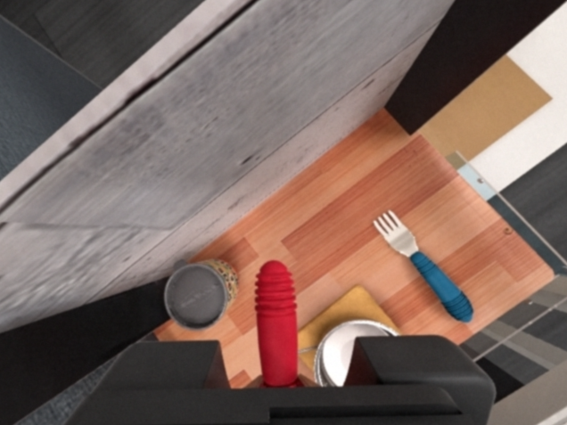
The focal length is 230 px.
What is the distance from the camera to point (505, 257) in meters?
0.272

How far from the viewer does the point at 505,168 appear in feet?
1.520

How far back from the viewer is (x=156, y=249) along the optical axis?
0.180 metres

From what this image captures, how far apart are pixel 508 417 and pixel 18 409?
448mm

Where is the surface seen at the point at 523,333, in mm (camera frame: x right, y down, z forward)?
(597, 306, 623)

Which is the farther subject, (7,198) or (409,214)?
(409,214)

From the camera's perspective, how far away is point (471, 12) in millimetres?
160

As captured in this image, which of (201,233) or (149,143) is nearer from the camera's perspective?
(149,143)

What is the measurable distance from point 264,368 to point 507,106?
0.616m

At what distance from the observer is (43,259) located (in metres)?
0.095

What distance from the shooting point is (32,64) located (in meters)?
0.532

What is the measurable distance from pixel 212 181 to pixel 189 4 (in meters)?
1.519

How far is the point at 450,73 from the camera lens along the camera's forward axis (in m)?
0.198

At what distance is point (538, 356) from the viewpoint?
561 millimetres

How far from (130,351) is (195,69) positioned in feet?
0.250

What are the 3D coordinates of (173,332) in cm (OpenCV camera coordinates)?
(-14.5, 15.6, 28.9)

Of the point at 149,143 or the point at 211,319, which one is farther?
the point at 211,319
